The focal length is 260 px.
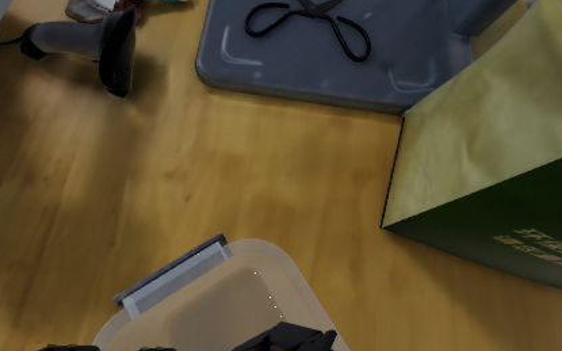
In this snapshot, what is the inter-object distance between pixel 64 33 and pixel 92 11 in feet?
0.37

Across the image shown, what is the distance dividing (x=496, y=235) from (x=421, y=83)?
26.1cm

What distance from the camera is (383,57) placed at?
0.43 meters

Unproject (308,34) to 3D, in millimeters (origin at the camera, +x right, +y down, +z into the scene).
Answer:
(34, -226, 422)

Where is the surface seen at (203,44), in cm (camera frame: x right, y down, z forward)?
(-12.5, -20.1, 38.2)

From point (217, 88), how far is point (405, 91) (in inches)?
11.20

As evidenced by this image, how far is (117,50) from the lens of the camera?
1.001 ft

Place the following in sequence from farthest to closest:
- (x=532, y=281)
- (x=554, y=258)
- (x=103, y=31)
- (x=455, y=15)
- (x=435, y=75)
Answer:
(x=455, y=15)
(x=435, y=75)
(x=532, y=281)
(x=103, y=31)
(x=554, y=258)

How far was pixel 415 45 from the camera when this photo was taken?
0.45m

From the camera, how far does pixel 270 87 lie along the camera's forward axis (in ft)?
1.24

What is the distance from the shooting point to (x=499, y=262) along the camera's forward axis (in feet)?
1.08

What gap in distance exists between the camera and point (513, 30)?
225 mm

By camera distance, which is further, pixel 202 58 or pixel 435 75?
pixel 435 75

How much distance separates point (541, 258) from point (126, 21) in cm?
52.2

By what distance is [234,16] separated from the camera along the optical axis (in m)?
0.41

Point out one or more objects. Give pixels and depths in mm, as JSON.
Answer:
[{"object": "handheld scanner", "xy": [94, 45], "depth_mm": 308}, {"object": "large scissors", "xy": [316, 12], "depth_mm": 431}]

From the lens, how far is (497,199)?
216 millimetres

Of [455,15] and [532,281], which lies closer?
[532,281]
